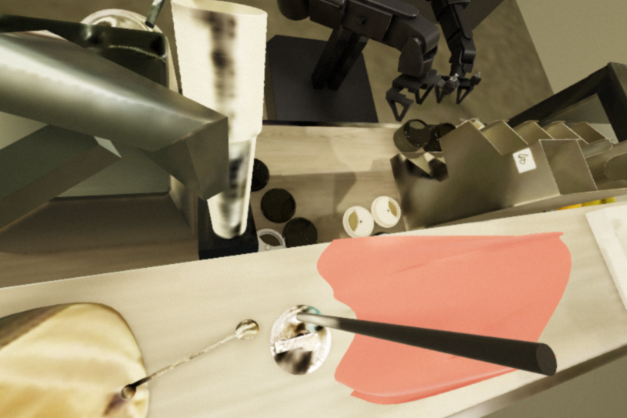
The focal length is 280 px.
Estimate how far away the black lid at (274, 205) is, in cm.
70.0
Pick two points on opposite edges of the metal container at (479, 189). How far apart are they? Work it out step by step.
Physical span ≈ 22.7 cm
Edge pixels: (531, 121), (543, 210)
Span in pixels = sqrt((543 - 531)^2 + (210 - 121)^2) = 90 px
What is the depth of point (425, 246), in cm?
19.2
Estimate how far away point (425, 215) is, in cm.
74.6
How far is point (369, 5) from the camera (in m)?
0.60
